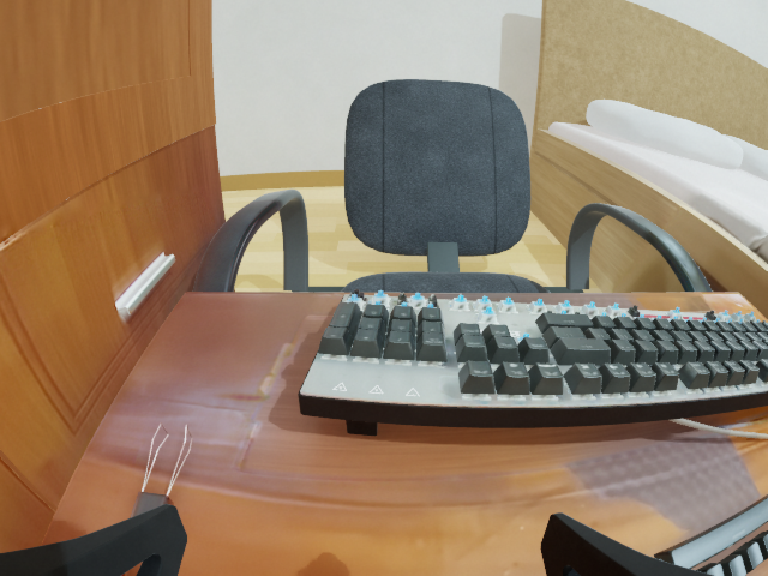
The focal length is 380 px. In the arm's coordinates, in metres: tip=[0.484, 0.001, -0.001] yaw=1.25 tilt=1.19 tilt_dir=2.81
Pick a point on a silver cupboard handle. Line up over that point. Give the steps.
Silver cupboard handle: at (131, 304)
Where the gripper would land: below the picture
Error right in the picture ≈ -0.234 m
Error up in the picture ≈ 0.219 m
Picture right, in the arm's axes = (cos(yaw), sin(yaw)) = (cos(1.25), sin(1.25)) = (0.315, 0.949)
Picture up, in the arm's axes = (-sin(yaw), cos(yaw)) = (-0.949, 0.315)
Move = error right × picture right + error up × picture up = -0.234 × (0.315, 0.949) + 0.219 × (-0.949, 0.315) = (-0.282, -0.153) m
New position = tip + move = (0.484, 0.001) + (-0.282, -0.153) = (0.202, -0.152) m
Length of the move = √((-0.282)² + (-0.153)²) = 0.321 m
Already lined up (within 0.02 m)? 0.321 ≥ 0.02, so no
